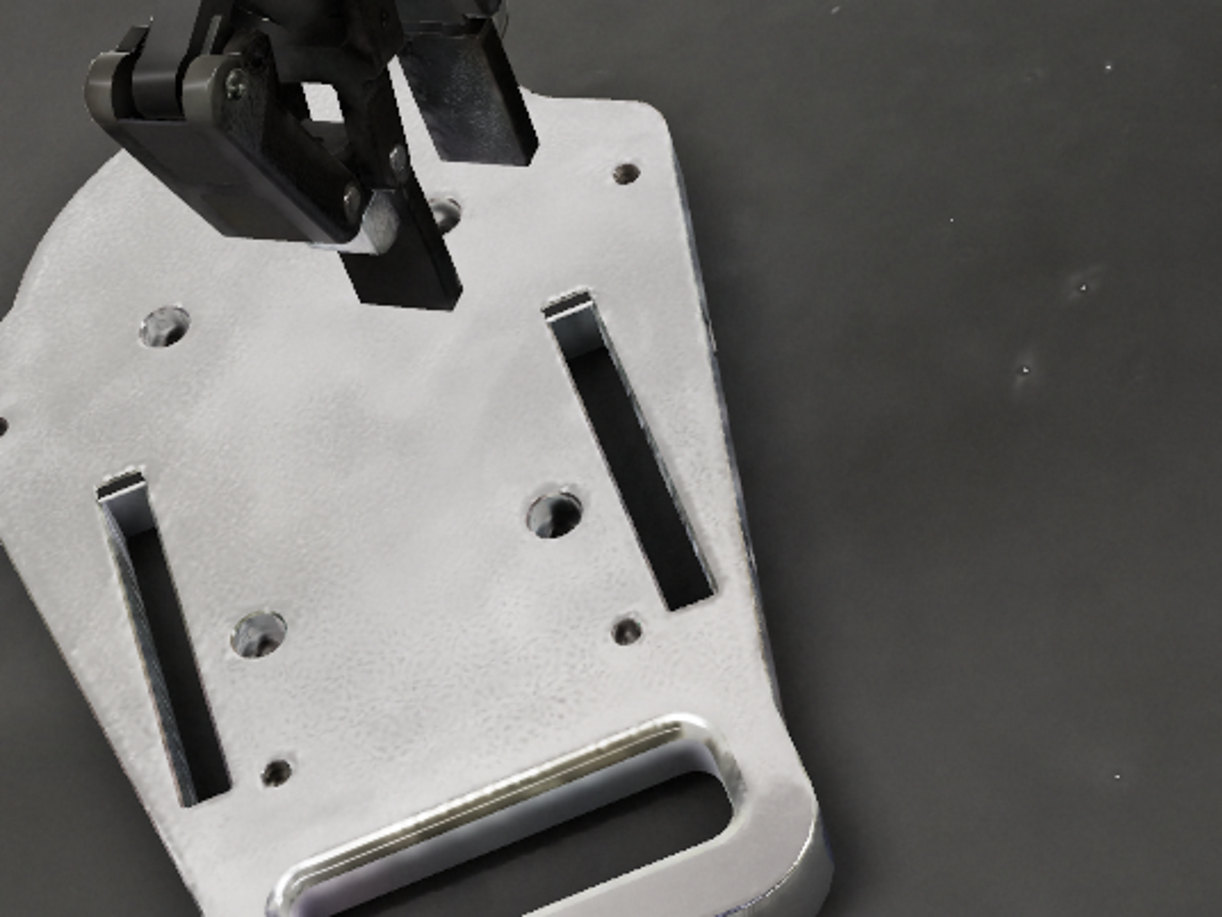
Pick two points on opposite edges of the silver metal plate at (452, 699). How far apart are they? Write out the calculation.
Real size ≈ 15.4 cm
Opposite edges: (84, 697), (731, 437)
Size in the image = √((731 - 84)² + (697 - 437)²) = 697 px
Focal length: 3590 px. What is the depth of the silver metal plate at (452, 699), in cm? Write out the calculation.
Depth = focal length · real size / size in the image = 3590 · 15.4 / 697 = 79.3 cm
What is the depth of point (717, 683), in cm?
75.0
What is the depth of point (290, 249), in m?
0.87
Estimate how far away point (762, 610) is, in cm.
77.8
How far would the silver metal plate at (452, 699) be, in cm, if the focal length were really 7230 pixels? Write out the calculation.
Depth = focal length · real size / size in the image = 7230 · 15.4 / 697 = 159.7 cm
